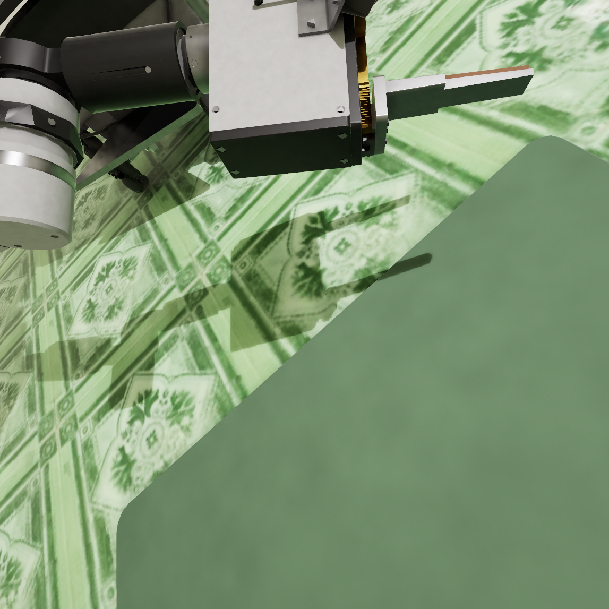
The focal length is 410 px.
Point column 478, row 332 and point column 268, row 84: which one is nearer to the camera? Tell me briefly. -> Point column 268, row 84 is closer.
Find the distance between point column 314, row 534 and the camera. Tell me briefly. -> Roughly 12.9 in.
Does the camera see point column 127, row 3 at a greater distance than point column 543, row 497? -> Yes
